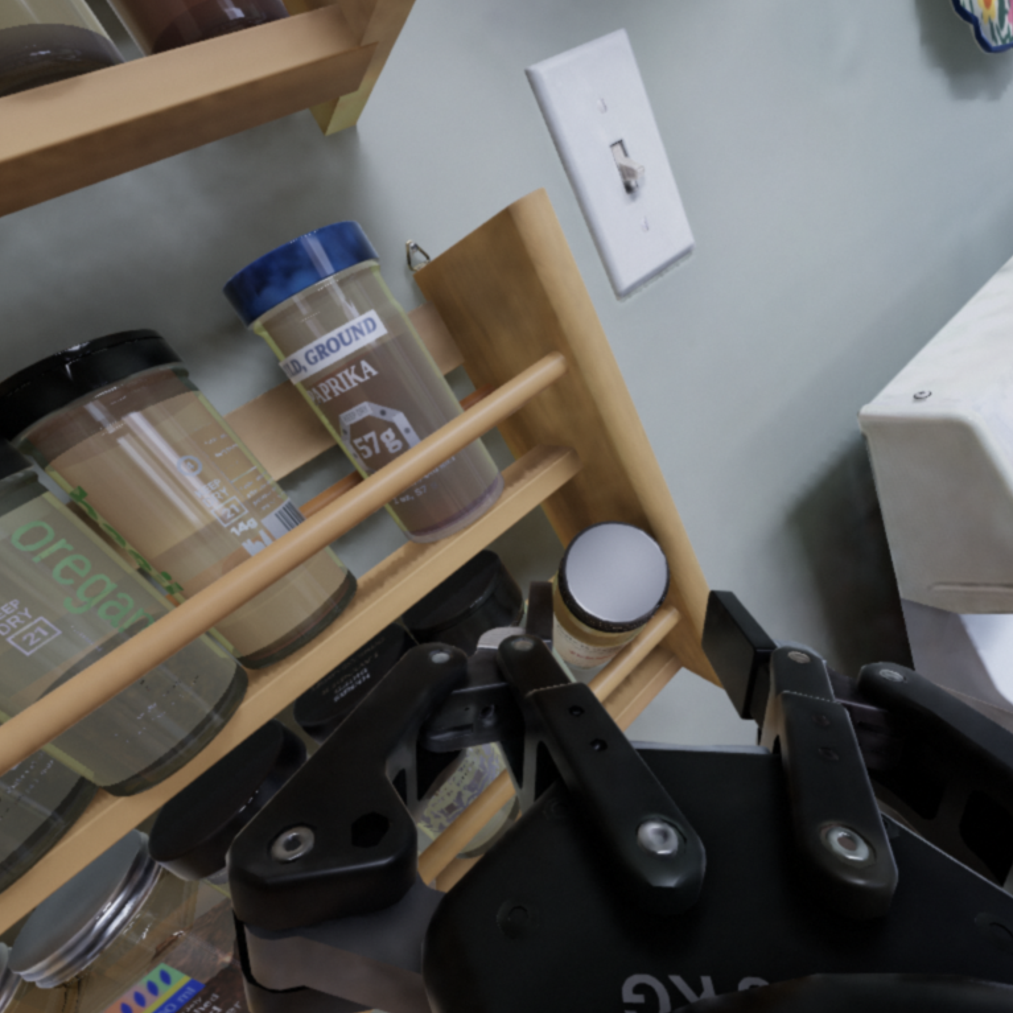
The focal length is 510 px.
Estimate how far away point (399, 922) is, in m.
0.067
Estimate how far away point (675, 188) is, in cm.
30.1
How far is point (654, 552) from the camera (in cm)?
20.0
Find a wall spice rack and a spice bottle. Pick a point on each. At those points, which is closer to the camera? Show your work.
Wall spice rack: at (556, 386), depth ≈ 19.6 cm
Spice bottle: at (355, 388), depth ≈ 16.9 cm
Comparison: 16.9 < 19.6
Answer: spice bottle
